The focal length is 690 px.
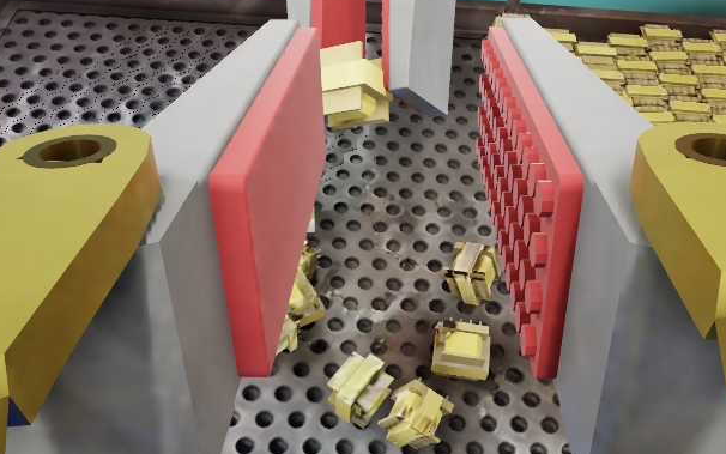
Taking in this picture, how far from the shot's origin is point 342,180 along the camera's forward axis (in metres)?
0.276

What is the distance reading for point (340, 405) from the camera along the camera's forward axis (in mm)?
207

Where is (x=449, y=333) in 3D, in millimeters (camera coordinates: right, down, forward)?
(28, 34, 221)

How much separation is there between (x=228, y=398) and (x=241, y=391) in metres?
0.162

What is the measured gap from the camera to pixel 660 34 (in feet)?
1.063

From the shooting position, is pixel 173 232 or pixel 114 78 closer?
pixel 173 232

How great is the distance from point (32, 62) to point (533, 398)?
0.252 metres

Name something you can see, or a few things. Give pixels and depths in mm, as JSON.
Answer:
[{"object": "packed transformer", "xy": [685, 88], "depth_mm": 303}]

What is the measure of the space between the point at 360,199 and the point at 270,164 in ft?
0.664

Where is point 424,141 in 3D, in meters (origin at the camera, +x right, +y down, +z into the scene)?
(0.026, -0.036, 0.291)

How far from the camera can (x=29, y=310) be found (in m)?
0.031

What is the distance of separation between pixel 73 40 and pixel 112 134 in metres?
0.302

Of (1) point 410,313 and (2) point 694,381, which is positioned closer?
(2) point 694,381

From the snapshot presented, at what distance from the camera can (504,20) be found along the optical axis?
0.339ft

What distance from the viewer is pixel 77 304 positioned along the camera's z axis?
0.036 metres

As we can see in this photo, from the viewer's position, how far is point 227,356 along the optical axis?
2.48 inches

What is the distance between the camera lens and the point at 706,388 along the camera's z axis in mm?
48

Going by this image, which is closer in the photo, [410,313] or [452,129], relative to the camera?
[410,313]
